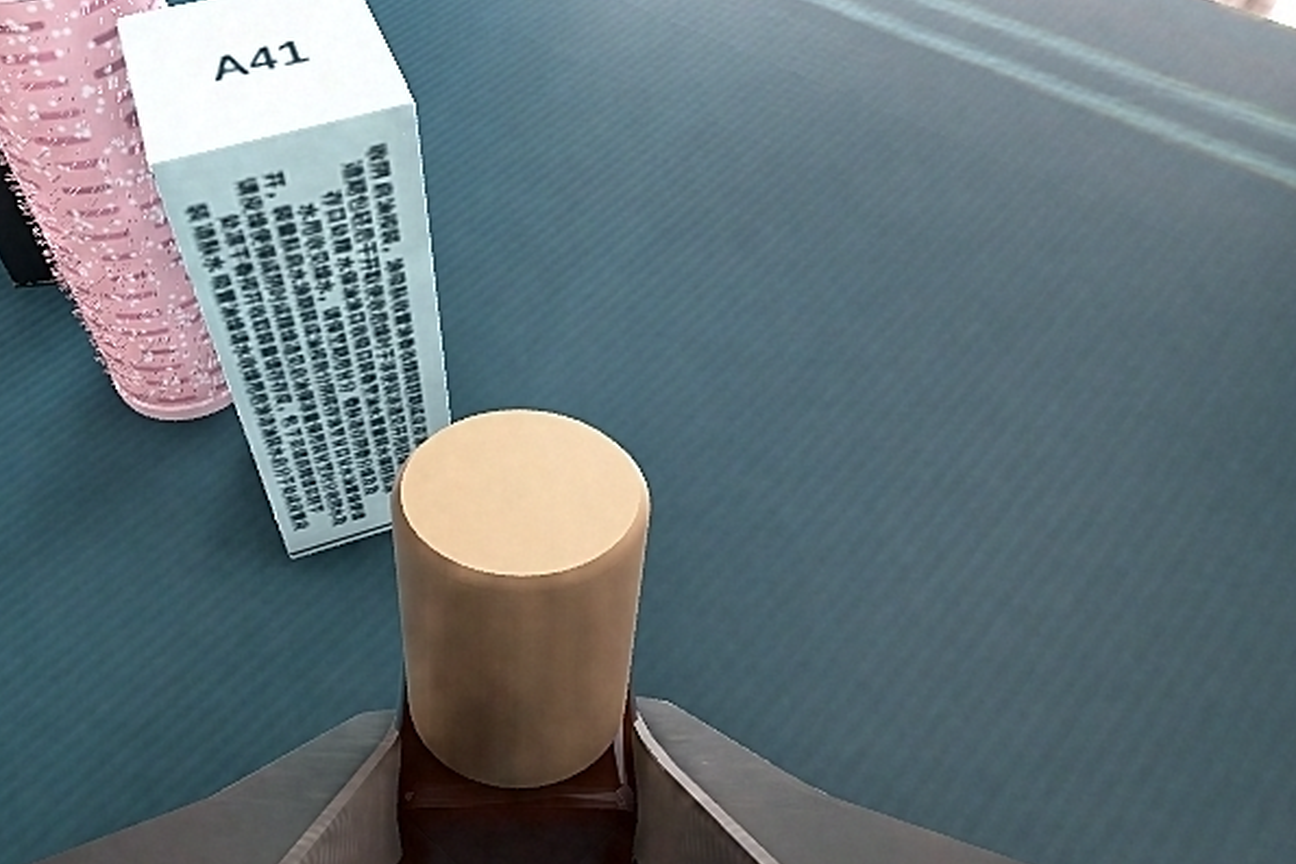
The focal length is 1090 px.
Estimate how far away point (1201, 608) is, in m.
0.134
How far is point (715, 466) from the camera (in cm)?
15.0
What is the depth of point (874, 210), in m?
0.179
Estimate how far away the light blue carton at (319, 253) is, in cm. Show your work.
Real size: about 2.4 cm
Edges: (194, 292), (429, 220)
Apparent size = sqrt((429 - 194)^2 + (292 - 220)^2) = 246 px
Distance from the camera = focal length * real size / apparent size = 1090 * 2.4 / 246 = 10.6 cm
